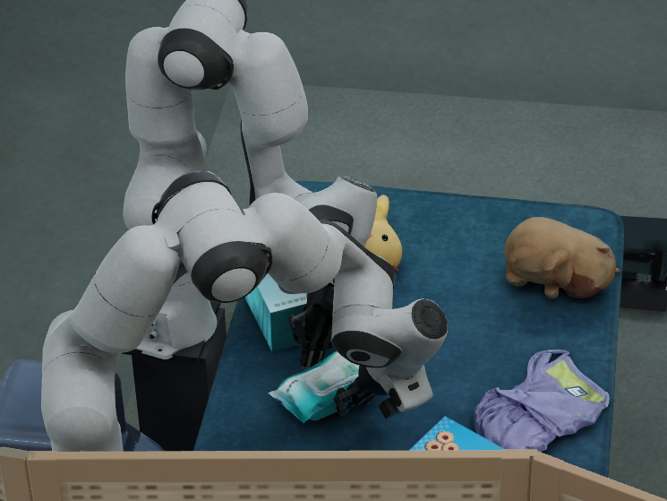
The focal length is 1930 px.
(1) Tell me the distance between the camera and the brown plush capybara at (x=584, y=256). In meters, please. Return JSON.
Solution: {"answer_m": 3.54}
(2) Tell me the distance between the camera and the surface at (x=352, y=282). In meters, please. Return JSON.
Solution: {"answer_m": 3.12}
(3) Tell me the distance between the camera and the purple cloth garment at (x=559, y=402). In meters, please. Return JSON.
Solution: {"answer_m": 3.34}
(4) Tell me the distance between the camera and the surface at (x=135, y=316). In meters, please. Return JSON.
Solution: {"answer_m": 2.82}
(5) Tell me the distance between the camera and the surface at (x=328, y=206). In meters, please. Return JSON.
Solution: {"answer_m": 3.27}
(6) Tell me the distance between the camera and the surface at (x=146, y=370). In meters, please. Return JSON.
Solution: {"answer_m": 3.54}
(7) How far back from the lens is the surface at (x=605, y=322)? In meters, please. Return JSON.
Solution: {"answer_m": 3.55}
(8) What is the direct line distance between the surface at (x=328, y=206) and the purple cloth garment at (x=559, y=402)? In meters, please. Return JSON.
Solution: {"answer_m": 0.53}
